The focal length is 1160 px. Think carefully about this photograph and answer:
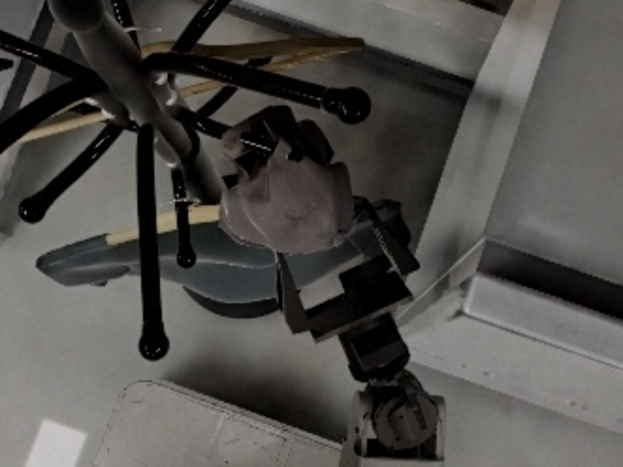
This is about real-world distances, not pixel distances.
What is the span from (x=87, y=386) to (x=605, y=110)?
1.657m

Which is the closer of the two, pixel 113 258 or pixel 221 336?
pixel 113 258

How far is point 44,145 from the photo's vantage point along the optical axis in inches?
93.85

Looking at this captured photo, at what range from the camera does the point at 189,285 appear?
188.0cm

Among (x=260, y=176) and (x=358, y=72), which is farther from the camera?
(x=358, y=72)

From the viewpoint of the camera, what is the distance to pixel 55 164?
2.378m

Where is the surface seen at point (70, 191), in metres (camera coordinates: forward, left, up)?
(2.371, 0.487, 0.086)

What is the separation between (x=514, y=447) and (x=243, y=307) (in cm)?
59.9

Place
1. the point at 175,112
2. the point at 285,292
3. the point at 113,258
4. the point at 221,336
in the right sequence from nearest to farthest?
1. the point at 175,112
2. the point at 285,292
3. the point at 113,258
4. the point at 221,336

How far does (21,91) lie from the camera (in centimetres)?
240.0

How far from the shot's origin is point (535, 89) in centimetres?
85.4

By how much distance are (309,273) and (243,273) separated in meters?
0.142

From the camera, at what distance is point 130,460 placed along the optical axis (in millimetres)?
2062

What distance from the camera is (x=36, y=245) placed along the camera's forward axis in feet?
7.735

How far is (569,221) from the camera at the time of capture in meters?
0.842

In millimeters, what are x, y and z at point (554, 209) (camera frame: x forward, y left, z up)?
(843, -177, 17)

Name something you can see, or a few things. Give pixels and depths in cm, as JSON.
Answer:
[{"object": "empty light wooden hanger", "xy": [335, 48], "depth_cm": 119.8}, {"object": "grey cloth cap", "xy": [271, 217], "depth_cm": 100.9}, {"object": "black coat rack", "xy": [104, 44], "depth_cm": 69.1}]

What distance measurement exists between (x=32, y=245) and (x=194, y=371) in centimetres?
41.4
